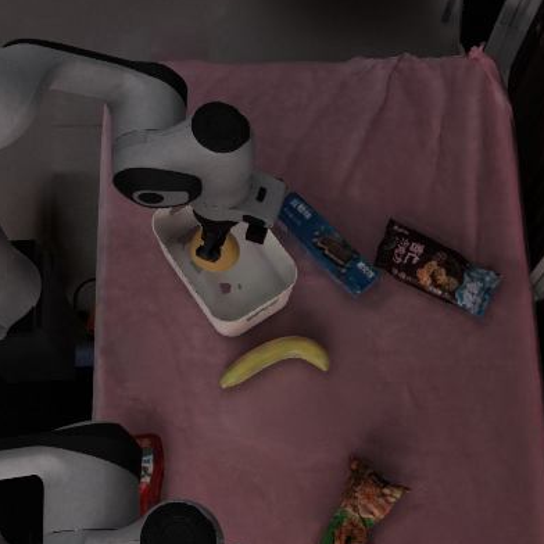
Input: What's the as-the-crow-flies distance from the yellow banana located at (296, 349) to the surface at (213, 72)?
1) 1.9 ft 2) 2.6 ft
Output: 1
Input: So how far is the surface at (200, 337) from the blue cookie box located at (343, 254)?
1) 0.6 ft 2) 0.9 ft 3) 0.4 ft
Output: 2
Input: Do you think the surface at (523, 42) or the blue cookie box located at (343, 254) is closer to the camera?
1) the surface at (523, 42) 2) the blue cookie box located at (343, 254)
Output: 2
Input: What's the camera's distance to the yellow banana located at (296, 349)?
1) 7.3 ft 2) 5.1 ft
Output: 2
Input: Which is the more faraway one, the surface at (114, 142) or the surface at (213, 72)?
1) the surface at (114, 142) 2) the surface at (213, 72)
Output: 2
